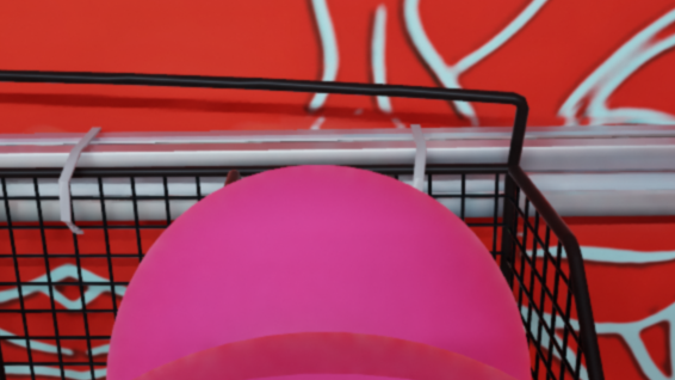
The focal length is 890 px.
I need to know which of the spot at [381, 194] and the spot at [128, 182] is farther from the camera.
the spot at [128, 182]
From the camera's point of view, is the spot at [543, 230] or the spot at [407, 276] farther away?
the spot at [543, 230]
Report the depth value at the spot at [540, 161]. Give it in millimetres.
about 350 millimeters
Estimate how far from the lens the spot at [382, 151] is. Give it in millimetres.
about 349 millimeters
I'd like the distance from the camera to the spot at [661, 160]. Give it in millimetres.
about 350 millimeters
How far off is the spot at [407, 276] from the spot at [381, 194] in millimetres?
about 21 millimeters
